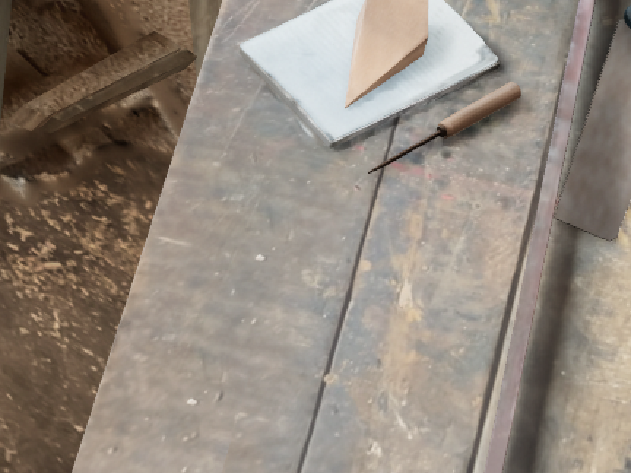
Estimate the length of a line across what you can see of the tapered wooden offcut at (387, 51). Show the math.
Physical size ≈ 7.7 cm
Endpoints: (353, 47), (422, 56)
Apparent size = √((422 - 353)² + (56 - 47)²) = 70 px
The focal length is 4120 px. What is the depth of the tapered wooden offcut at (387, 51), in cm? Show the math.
Depth = focal length · physical size / apparent size = 4120 · 7.7 / 70 = 453.2 cm
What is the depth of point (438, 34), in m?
4.481
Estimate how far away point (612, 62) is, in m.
4.497
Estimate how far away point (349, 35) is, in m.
4.461
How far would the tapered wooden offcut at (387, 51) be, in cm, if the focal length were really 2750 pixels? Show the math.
Depth = focal length · physical size / apparent size = 2750 · 7.7 / 70 = 302.5 cm
